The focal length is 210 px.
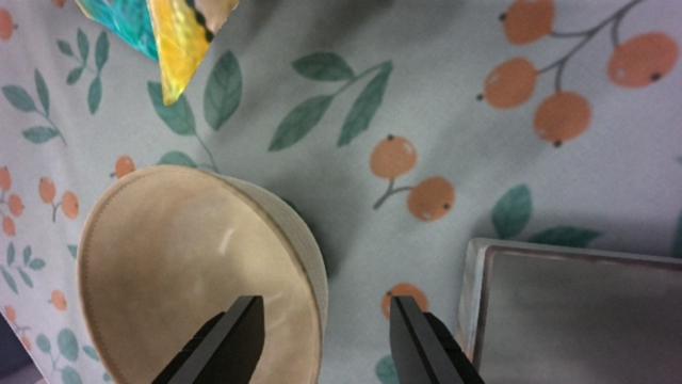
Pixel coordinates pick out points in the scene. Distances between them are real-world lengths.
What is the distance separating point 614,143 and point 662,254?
0.170 ft

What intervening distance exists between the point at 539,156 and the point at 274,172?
137mm

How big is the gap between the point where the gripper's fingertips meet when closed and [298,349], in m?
0.05

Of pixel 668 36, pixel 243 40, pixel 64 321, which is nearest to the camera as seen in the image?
pixel 668 36

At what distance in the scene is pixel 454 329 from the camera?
114 mm

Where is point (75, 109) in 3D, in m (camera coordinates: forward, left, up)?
(0.165, 0.209, 0.065)

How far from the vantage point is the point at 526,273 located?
0.09 metres

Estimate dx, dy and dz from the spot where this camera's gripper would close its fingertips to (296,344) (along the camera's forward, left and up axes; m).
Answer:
(0.037, 0.018, -0.032)

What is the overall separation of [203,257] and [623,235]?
0.22m

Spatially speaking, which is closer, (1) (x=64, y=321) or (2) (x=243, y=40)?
(2) (x=243, y=40)

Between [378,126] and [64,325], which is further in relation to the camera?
[64,325]

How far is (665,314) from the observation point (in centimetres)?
7.6

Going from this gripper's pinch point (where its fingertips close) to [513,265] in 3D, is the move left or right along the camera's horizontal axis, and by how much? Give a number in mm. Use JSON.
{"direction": "right", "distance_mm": 76}

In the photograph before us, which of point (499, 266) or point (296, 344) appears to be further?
point (296, 344)

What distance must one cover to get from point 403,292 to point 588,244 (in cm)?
8.7

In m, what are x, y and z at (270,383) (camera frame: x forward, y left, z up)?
(0.102, 0.034, -0.093)

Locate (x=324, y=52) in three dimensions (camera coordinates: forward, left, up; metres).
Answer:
(0.114, 0.009, 0.076)

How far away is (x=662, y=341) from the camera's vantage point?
0.08 meters

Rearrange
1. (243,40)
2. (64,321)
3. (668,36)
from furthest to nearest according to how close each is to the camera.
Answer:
(64,321)
(243,40)
(668,36)

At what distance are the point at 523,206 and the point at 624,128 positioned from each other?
4.8 centimetres

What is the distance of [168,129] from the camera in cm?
14.5

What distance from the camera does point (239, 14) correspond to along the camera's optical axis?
12.4 centimetres

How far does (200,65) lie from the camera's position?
0.439 ft

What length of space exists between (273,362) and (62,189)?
23.2cm

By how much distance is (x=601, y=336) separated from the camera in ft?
0.27

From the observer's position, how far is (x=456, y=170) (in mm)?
105

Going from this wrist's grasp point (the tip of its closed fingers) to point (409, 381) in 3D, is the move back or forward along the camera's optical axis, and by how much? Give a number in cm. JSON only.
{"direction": "back", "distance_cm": 1.6}
